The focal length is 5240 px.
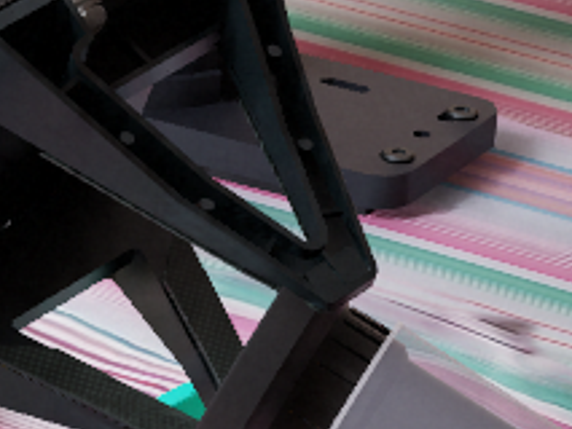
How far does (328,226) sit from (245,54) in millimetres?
37

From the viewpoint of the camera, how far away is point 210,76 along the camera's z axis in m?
1.467

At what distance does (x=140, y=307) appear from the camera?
1051 mm

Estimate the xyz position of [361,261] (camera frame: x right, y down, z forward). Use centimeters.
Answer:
(1.4, 0.9, 97.5)

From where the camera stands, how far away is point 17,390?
1.023m

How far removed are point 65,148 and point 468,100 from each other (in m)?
0.525

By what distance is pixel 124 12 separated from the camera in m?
0.987

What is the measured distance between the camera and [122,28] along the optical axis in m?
0.990

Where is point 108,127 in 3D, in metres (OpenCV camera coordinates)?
(-0.033, -0.016, 0.970)

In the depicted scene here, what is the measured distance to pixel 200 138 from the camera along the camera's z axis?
4.766ft

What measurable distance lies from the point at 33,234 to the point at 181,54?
0.234 ft

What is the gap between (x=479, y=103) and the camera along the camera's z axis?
58.38 inches

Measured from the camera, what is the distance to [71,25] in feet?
3.177

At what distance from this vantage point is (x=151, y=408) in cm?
101.9

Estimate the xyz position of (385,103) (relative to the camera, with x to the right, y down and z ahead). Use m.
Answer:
(0.028, -0.031, 1.479)
